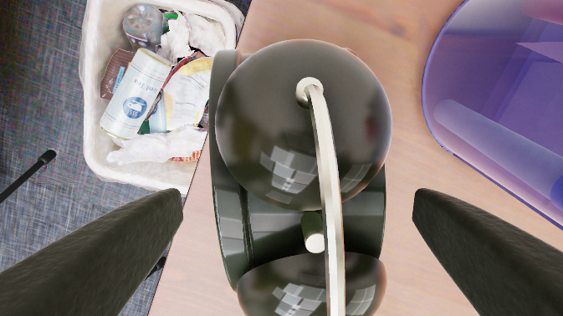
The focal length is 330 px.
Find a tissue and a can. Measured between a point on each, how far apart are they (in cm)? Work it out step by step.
Tissue: pixel (173, 49), depth: about 54.8 cm
Can: pixel (140, 70), depth: about 50.5 cm
Difference across the image: about 5.7 cm
Depth difference = 54.8 - 50.5 = 4.3 cm
Straight-line distance = sqrt(difference across the image^2 + depth difference^2) = sqrt(5.7^2 + 4.3^2) = 7.1 cm
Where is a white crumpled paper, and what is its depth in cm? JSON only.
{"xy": [169, 149], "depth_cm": 59.9}
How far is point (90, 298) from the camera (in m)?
0.07
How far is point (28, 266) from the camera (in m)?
0.06
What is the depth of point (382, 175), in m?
0.10
